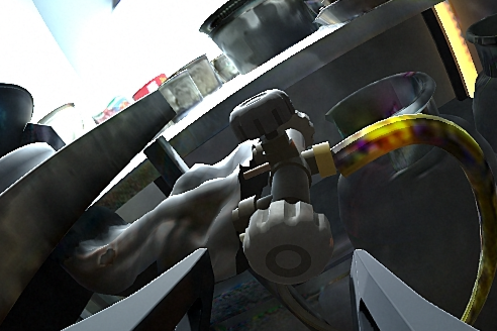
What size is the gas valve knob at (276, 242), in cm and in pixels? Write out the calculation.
True size ≈ 2.8 cm
Edges: (243, 242), (333, 242)
Size in the image = 333 − 243 = 90 px
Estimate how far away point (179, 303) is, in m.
0.060
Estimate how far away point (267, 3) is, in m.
0.535
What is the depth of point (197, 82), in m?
0.851
